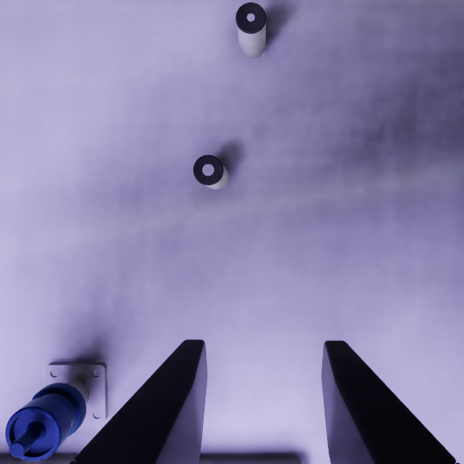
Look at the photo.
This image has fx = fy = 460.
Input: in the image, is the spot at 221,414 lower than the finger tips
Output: yes
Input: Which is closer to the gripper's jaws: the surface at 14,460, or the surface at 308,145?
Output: surface at 308,145
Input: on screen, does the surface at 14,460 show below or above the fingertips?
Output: below
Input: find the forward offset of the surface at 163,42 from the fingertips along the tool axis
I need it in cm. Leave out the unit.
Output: 7.0
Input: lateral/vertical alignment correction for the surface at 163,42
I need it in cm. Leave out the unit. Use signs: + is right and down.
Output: (-2.9, -5.7)
